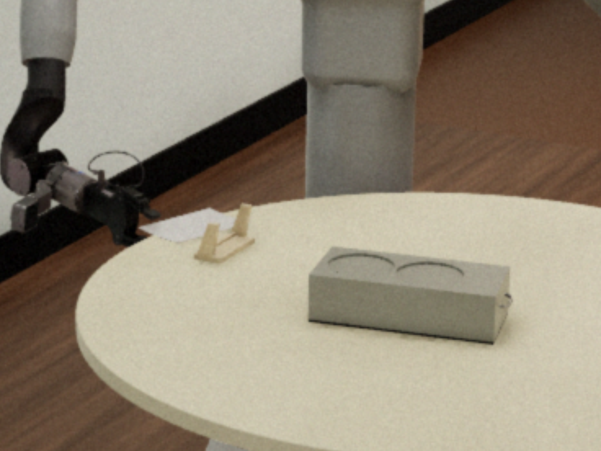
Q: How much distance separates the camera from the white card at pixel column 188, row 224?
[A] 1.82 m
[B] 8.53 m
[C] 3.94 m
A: C
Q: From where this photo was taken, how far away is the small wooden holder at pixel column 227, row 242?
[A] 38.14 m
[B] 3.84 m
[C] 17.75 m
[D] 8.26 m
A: B
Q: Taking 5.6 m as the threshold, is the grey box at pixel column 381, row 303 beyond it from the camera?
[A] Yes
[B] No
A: B
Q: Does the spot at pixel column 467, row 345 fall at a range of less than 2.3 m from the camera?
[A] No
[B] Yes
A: A
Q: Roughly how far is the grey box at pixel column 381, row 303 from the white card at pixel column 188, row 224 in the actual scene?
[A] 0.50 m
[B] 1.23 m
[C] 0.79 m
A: A
